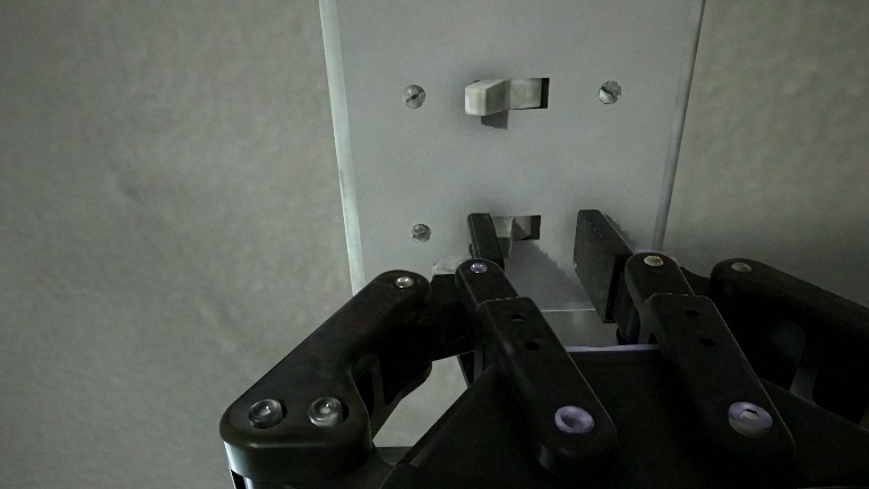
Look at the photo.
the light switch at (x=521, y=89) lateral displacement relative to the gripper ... 0.006 metres left
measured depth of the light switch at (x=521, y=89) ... 0.158 metres
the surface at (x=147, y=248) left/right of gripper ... left
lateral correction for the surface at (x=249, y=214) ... left
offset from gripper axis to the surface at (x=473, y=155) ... 0.020 metres left, 0.027 metres up
